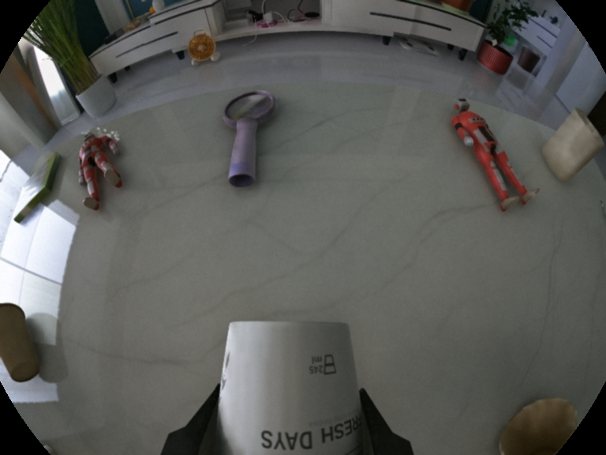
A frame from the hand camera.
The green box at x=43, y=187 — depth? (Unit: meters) 0.208 m
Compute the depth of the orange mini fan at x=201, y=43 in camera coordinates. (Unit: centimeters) 106.1 cm
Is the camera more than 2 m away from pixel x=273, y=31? Nope
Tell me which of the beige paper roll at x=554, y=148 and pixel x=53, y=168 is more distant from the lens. Pixel x=53, y=168
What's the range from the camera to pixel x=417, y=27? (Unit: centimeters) 104.5 cm
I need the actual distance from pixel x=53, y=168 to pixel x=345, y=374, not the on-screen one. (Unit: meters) 0.507 m
